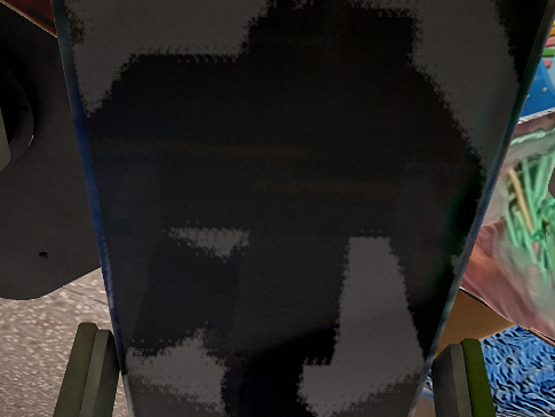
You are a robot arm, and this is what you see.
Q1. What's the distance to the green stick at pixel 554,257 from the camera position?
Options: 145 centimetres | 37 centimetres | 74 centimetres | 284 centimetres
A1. 37 centimetres

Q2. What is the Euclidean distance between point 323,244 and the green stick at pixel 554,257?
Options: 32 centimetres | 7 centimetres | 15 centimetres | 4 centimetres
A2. 32 centimetres

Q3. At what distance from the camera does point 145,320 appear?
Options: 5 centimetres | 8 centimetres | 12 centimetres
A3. 12 centimetres

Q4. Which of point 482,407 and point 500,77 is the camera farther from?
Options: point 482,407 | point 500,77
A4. point 482,407

